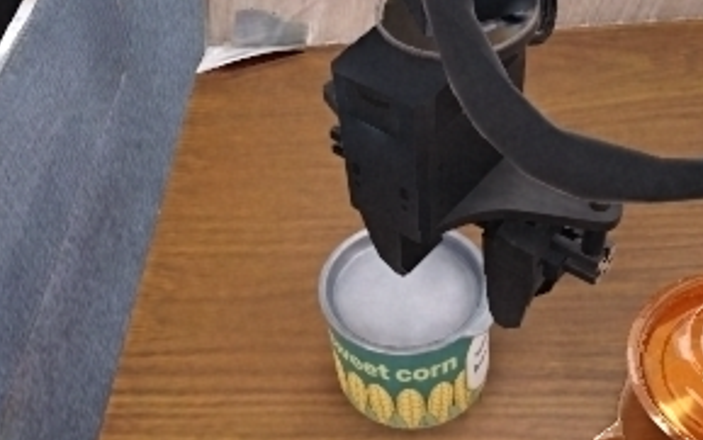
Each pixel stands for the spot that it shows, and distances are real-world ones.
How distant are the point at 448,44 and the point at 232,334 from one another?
11.56 inches

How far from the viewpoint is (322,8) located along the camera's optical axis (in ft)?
1.720

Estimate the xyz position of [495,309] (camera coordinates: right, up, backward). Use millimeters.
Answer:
(47, -30, -284)

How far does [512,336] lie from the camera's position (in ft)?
1.233

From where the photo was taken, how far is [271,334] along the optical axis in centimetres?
39.1

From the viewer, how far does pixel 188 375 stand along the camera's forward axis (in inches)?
14.97

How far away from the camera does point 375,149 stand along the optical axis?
0.220 m

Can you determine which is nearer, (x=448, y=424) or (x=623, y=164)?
(x=623, y=164)

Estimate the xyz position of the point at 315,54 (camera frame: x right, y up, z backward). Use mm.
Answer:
(-23, 101, -536)

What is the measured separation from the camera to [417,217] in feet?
0.747

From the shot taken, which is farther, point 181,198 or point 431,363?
point 181,198

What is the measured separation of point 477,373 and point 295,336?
8.9 cm

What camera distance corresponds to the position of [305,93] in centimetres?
51.1

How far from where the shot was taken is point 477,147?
23.2 centimetres

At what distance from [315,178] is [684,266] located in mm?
188

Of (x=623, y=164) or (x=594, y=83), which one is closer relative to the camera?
(x=623, y=164)

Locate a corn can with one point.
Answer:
[407, 397]
